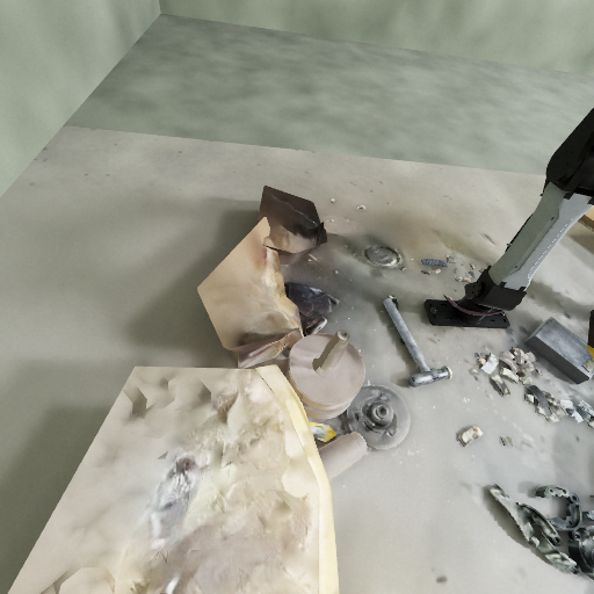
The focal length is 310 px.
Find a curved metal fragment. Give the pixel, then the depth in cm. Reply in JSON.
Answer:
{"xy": [547, 549], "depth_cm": 49.2}

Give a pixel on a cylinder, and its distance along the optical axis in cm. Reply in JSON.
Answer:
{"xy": [337, 449], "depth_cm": 51.3}

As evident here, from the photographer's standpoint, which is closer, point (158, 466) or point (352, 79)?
point (158, 466)

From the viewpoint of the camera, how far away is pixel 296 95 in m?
1.42

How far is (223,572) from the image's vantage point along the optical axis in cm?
35.9

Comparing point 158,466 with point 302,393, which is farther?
point 302,393

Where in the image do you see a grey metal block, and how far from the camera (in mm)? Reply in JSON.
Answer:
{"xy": [559, 342], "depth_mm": 714}

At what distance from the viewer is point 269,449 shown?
0.41 m

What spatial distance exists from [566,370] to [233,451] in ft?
2.42

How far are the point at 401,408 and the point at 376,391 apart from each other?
5.6cm

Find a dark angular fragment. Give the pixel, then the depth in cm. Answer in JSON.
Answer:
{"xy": [282, 209], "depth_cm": 81.8}

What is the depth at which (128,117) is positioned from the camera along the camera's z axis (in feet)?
3.73

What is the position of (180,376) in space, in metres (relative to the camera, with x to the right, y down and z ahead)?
(-0.167, 0.114, 0.451)

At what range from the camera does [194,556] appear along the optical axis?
0.38 m

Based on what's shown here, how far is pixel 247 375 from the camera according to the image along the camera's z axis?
465mm

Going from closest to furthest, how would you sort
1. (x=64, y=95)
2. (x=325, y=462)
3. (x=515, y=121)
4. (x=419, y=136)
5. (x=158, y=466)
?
1. (x=158, y=466)
2. (x=325, y=462)
3. (x=64, y=95)
4. (x=419, y=136)
5. (x=515, y=121)

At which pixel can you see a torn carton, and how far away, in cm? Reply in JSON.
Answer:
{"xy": [253, 317], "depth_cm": 54.9}

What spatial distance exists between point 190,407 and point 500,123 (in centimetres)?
183.8

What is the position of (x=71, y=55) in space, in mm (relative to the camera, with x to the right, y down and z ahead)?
(-775, -831, 1080)

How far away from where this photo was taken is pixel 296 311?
63.8 centimetres

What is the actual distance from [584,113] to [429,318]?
75.88 inches

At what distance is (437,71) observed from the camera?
6.098 ft
